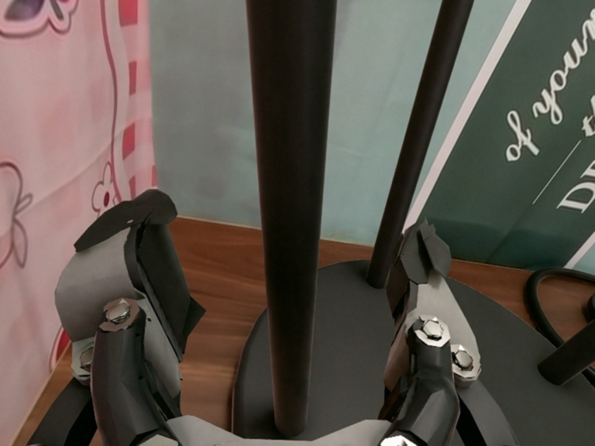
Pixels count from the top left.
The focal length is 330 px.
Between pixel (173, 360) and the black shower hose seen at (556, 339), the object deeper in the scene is the black shower hose seen at (556, 339).
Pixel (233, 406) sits 231 millimeters from the camera.
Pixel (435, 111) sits 264 millimeters from the camera.
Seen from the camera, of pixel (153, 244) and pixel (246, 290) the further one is pixel (246, 290).
